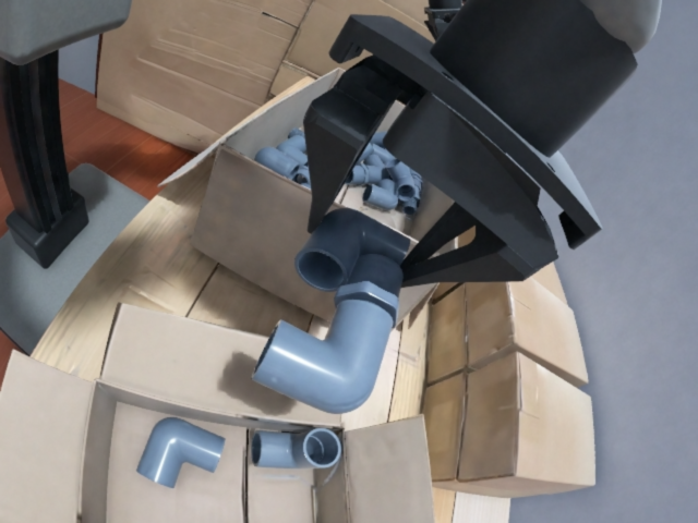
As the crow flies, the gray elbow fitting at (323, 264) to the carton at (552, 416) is 21.9 cm.
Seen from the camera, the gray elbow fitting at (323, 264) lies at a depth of 16.0 cm.
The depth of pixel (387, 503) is 14.5 cm.
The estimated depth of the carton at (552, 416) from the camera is 19.6 cm.
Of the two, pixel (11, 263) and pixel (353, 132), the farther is pixel (11, 263).
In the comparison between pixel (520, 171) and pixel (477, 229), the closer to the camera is pixel (520, 171).
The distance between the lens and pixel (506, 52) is 6.2 cm.
